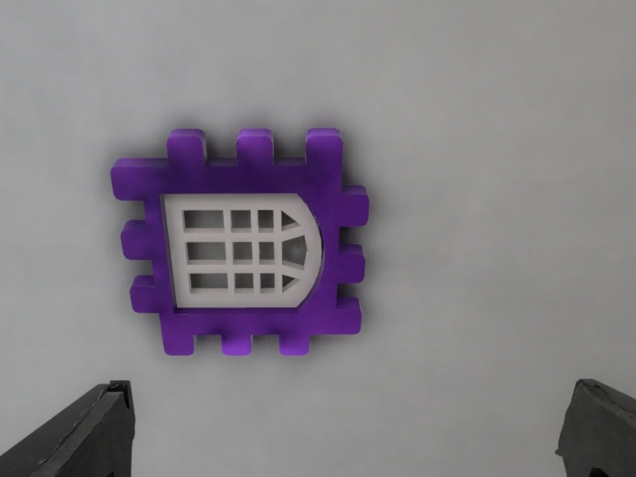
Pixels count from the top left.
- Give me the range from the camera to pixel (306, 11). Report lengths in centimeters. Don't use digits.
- Eleven centimetres
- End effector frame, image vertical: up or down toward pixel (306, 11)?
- Up
